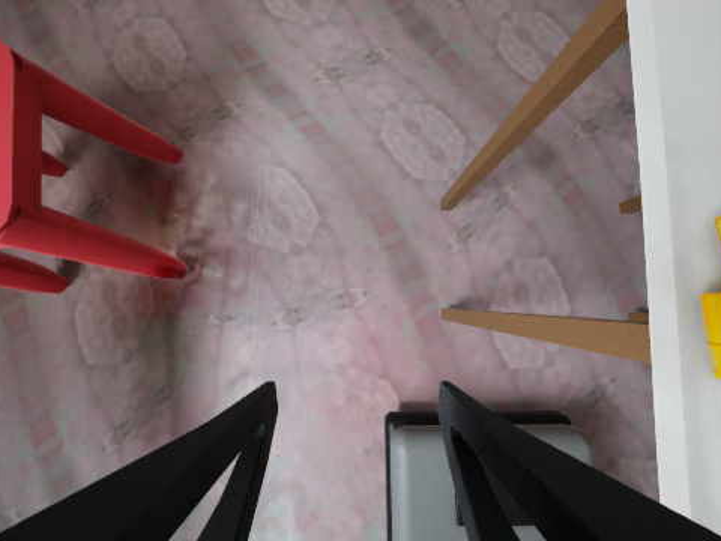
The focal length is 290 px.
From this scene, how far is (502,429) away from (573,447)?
0.842 m

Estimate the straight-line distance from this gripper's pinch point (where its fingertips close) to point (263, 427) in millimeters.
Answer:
34

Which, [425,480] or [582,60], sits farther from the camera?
[425,480]

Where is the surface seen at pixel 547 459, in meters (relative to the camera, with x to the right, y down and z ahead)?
(0.036, 0.037, 0.058)

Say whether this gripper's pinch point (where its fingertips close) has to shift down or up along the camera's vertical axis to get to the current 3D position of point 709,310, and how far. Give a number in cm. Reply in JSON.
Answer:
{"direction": "up", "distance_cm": 2.2}

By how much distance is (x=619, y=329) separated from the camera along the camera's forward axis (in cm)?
28.9

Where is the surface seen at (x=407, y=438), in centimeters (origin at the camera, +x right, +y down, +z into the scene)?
(10.8, 38.9, 68.8)

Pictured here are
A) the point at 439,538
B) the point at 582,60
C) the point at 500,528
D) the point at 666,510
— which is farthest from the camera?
the point at 439,538

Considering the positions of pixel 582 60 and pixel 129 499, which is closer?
pixel 129 499

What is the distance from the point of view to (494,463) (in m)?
0.067

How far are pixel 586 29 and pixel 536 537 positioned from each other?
36.60 inches

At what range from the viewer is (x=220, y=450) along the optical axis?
6.6 cm

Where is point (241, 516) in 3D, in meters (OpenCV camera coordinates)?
(-0.033, 0.066, 0.078)

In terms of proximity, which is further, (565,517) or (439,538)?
(439,538)

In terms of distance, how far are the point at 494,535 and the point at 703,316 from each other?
0.216 m

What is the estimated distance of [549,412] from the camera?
798 mm

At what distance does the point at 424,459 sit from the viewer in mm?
671

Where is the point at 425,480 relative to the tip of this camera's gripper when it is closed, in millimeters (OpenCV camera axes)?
(147, 426, 558)

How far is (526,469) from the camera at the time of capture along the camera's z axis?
55 mm

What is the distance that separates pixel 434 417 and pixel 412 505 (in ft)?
0.654

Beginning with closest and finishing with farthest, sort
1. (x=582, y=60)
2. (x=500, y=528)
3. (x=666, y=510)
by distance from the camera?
(x=666, y=510) → (x=500, y=528) → (x=582, y=60)

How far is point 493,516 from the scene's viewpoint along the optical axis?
0.079 meters

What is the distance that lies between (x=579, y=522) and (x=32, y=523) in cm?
7.9

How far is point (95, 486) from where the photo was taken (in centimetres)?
4.9

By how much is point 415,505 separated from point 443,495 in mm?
68

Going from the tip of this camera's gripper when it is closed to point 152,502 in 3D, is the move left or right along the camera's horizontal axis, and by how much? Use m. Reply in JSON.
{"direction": "left", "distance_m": 0.032}

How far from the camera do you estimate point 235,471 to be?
0.283ft
